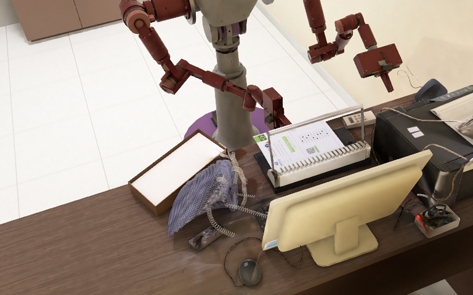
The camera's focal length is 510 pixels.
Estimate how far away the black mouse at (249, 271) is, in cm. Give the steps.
Real size ~ 7.6 cm
Edge pixels: (247, 259), (252, 284)
Size in pixels = sqrt((252 - 247)**2 + (284 - 259)**2) = 25 px
Depth = focal length * real size / size in pixels = 510 * 7.6 / 25 = 155.0 cm
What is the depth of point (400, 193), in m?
1.389
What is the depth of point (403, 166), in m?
1.313
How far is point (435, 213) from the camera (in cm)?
150.3
